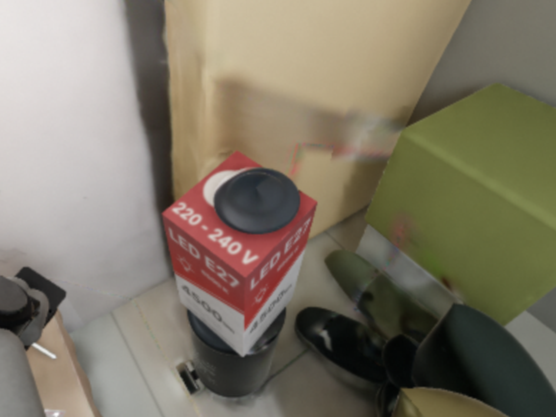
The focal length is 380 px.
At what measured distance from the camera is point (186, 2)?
17.23 inches

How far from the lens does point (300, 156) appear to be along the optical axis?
2.410ft

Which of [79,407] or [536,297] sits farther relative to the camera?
[536,297]

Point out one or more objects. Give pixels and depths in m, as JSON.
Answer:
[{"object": "black pedal bin", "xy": [210, 354], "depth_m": 0.616}, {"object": "round black lid", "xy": [272, 190], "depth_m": 0.457}, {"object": "green box", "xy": [452, 197], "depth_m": 0.664}]

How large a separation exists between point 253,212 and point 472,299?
1.578ft

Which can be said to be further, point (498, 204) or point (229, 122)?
point (498, 204)

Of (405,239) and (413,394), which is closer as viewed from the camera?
(413,394)

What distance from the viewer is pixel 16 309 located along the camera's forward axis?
26.0 centimetres

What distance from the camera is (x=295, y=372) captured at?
81.5 centimetres

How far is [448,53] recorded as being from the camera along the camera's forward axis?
0.871 meters

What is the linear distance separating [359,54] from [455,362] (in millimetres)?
493

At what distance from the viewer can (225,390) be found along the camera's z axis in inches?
28.67

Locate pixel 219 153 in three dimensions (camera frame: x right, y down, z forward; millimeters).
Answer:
(-93, -84, 571)

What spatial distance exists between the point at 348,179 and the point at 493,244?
0.366m

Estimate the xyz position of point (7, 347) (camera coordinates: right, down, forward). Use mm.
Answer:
(-188, 97, 231)

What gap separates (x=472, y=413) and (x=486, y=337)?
0.314 meters

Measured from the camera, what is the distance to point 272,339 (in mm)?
609

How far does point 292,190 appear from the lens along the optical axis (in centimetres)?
47.3
